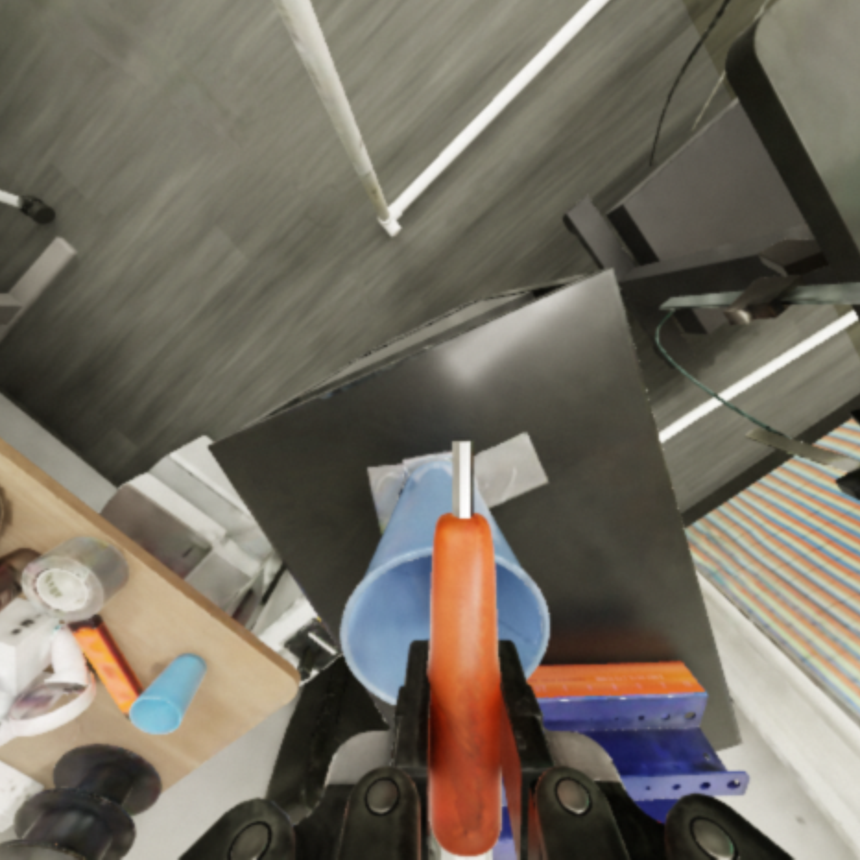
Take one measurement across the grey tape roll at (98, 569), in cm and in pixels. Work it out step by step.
True size ≈ 11.5 cm
Edge pixels: (56, 546), (97, 612)
Size in pixels = √((97 - 56)² + (612 - 546)²) = 78 px
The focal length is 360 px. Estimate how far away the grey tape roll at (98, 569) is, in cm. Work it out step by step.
Distance from the camera = focal length × true size / size in pixels = 360 × 11.5 / 78 = 53.1 cm
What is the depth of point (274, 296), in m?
1.155
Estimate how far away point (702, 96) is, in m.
1.041
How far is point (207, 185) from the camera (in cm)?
106.7
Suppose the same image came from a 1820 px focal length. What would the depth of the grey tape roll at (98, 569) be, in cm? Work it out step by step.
Distance from the camera = focal length × true size / size in pixels = 1820 × 11.5 / 78 = 268.3 cm
